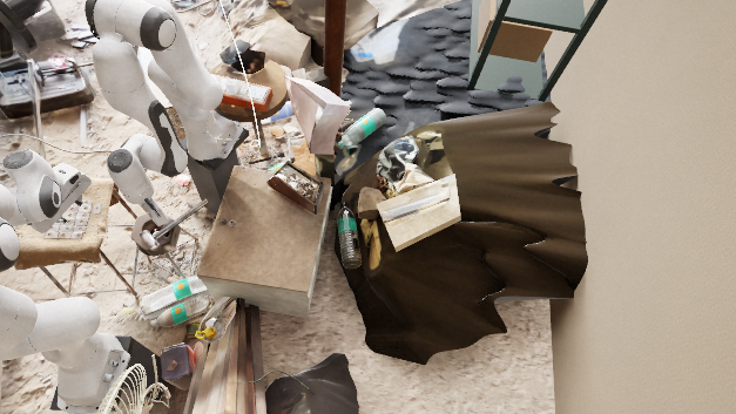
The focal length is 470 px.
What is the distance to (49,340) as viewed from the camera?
1.046 m

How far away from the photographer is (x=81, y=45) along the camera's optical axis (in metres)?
2.522

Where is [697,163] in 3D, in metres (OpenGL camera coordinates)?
(0.912, 0.120, -1.307)

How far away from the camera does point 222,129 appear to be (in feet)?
5.588

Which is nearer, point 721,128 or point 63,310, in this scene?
point 63,310

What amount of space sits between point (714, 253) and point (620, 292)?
41.3 cm

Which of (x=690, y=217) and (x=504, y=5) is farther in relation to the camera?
(x=504, y=5)

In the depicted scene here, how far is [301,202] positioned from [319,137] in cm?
26.7

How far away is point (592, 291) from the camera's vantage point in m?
1.747

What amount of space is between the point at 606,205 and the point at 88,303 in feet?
5.541

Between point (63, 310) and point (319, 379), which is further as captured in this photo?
point (319, 379)

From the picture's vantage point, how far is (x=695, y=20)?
142.3cm

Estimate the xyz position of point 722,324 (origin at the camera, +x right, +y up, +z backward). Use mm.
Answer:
(847, -280, -1128)

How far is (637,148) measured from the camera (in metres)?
1.610

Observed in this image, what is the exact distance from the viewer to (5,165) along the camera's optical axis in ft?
3.754

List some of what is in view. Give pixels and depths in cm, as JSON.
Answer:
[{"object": "stool", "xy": [35, 246], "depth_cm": 151.9}, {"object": "plastic container", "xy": [183, 357], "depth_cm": 161.5}, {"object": "bottle", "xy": [371, 123], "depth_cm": 213.8}]

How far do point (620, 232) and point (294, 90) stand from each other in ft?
3.981

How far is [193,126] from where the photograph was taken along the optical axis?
1.581 metres
